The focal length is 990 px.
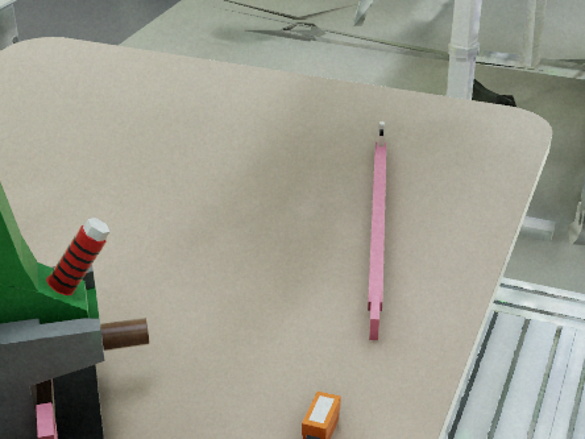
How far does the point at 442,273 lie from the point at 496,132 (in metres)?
0.244

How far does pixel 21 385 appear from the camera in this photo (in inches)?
21.21

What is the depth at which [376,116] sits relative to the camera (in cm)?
96.2

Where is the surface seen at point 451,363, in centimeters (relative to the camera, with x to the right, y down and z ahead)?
(10.4, 9.5, 64.7)

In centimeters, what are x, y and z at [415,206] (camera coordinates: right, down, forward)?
(10.1, -1.0, 81.8)

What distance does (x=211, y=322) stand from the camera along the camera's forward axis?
68.5 cm

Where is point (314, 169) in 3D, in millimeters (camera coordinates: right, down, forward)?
(19, -43, 872)

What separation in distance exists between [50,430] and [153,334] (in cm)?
15.3

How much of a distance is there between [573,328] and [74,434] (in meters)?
0.521

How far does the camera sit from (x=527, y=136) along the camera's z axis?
0.925 m

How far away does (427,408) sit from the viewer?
2.002 feet

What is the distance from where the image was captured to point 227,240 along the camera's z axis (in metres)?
0.775

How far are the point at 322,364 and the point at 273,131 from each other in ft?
1.121

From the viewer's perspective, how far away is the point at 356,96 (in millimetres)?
1000

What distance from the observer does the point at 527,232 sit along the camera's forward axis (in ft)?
8.003

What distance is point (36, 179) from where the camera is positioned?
858mm
